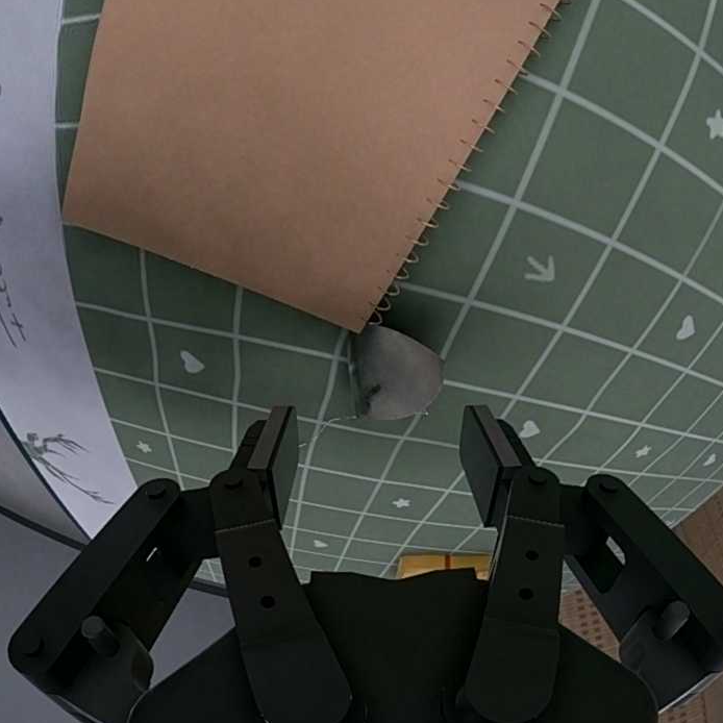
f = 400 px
<question>Is the tea bag near (398,381) or is the brown spiral notebook near (347,96) the farther one from the camera?</question>
<answer>The tea bag.</answer>
<question>From the viewpoint of this shot, is the spot at pixel (439,69) under 0.24m away? (Y/N)</question>
<answer>Y.</answer>
<question>Give the depth of the spot at pixel (347,483) relative to the camera. (in m)</question>
<answer>0.261m.</answer>
<question>Checking: how far is the spot at pixel (234,289) from my camera right now? (in m)</question>
<answer>0.168m.</answer>
<question>Find the distance between the spot at pixel (426,9) and the brown spiral notebook near (347,96). (in m)</question>
<answer>0.038m.</answer>
<question>What distance is the spot at pixel (546,317) from the camera at? (in m)</question>
<answer>0.166m.</answer>
<question>Depth comparison between the spot at pixel (521,110) and the spot at pixel (426,9): which is farther?</question>
<answer>The spot at pixel (521,110).</answer>
